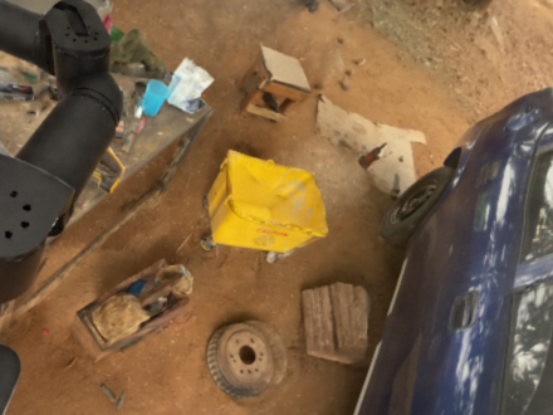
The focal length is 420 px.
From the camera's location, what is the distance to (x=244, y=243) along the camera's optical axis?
1.947m

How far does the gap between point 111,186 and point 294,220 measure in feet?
3.901

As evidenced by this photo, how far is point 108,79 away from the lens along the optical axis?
56.4cm

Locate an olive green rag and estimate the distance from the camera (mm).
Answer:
[127, 57], 1345 mm

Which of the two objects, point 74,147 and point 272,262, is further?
point 272,262

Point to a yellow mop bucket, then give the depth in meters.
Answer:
(267, 209), 2.233 meters

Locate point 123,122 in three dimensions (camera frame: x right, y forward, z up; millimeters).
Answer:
(-448, 1186, 248)

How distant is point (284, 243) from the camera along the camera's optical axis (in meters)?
1.998

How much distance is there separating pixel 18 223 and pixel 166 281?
1248 millimetres

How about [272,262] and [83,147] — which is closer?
[83,147]

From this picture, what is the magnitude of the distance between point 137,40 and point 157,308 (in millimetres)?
1018

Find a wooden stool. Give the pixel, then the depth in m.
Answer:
(277, 76), 2.536 m

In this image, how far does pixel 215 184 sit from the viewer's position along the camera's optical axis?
1955 millimetres

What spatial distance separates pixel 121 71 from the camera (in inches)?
52.84

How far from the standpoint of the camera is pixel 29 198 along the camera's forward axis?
0.376 metres

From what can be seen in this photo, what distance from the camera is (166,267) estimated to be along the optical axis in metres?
1.613

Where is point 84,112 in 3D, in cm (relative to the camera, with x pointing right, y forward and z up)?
(-24.2, 50.5, 12.0)

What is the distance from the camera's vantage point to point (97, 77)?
554mm

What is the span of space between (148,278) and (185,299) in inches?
7.79

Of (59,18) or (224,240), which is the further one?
(224,240)

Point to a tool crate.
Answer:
[94, 335]
